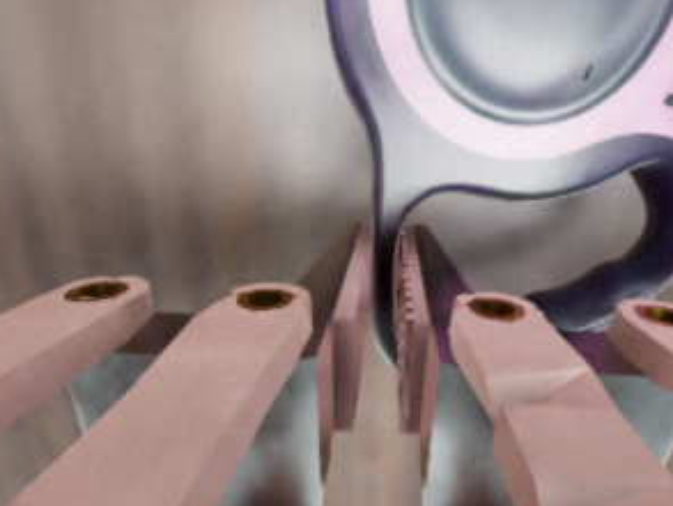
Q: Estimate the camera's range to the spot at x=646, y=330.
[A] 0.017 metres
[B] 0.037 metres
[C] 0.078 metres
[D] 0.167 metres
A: B
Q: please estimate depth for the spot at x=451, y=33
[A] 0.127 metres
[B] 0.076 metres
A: B
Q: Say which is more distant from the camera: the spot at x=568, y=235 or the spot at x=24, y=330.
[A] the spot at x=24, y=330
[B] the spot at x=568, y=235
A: B
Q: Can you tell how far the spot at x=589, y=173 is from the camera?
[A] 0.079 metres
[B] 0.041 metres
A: A
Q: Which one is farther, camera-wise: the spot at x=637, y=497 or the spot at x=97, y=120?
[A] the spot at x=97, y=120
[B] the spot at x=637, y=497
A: A
